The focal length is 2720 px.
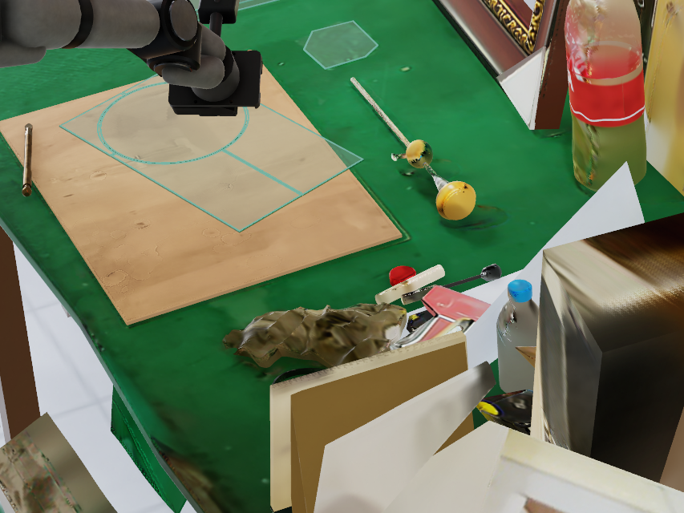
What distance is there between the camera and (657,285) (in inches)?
96.07

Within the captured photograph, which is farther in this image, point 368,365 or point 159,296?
point 159,296

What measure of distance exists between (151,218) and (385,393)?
624 millimetres

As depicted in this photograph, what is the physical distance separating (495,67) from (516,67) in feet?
0.221

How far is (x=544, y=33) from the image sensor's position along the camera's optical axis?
10.635 ft

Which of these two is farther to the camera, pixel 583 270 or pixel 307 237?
pixel 307 237

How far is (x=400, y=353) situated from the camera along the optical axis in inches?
103.68

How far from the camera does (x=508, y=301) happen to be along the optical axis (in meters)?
2.836

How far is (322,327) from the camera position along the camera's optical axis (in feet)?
9.705

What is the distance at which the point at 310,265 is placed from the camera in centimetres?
308.9

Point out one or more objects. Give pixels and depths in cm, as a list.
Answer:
- brown rag [342, 341]: 294.7 cm
- small cream bar [439, 272]: 304.9 cm
- brown plywood board [185, 263]: 310.2 cm

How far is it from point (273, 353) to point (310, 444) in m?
0.330

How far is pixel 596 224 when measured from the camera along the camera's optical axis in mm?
2944

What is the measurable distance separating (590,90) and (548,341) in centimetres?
60.8

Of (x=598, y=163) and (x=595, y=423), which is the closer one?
(x=595, y=423)

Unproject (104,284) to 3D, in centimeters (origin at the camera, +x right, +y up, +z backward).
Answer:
(-26.9, -3.2, -307.7)

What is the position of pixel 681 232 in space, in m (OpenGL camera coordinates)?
(0.310, 0.022, -2.483)

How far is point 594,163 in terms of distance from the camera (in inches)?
123.53
